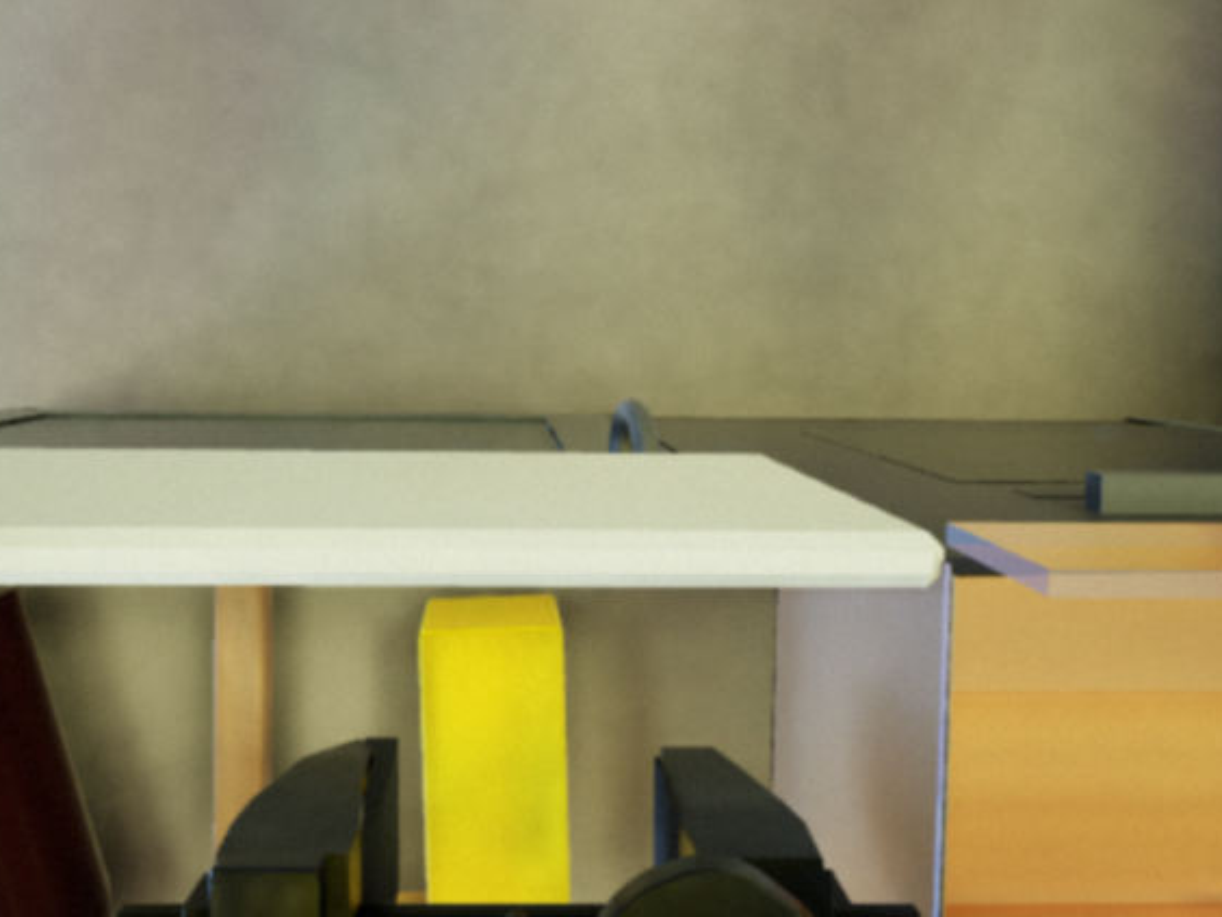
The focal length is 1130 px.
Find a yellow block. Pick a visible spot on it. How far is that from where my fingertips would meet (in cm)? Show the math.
Where the fingertips would meet: pixel (524, 816), depth ≈ 18.0 cm
Yellow block: pixel (512, 738), depth ≈ 22.0 cm
Ahead = object depth - fingertip depth = 22.0 - 18.0 = 4.0 cm
Right of the fingertips ≈ -0.3 cm
Down from the fingertips ≈ 0.0 cm
Distance = √(ahead² + right² + down²) = √(4.0² + (-0.3)² + 0.0²) = 4.0 cm
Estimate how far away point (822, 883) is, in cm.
13.0
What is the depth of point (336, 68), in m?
0.678
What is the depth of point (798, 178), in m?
0.692
